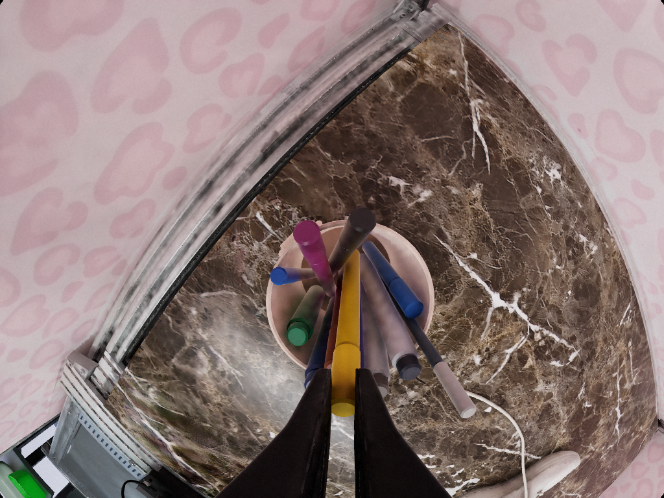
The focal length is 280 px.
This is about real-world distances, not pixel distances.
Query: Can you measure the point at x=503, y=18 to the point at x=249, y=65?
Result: 0.285 m
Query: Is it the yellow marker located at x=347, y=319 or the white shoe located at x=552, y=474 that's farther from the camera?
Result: the white shoe
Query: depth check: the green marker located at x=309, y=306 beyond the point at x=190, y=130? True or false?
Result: false
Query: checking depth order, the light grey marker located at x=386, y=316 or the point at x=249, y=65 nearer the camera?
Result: the light grey marker located at x=386, y=316
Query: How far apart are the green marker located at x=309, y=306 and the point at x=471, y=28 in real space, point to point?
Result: 0.379 m
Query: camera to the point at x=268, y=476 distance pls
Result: 0.044 m
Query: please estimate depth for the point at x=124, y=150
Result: 0.179 m
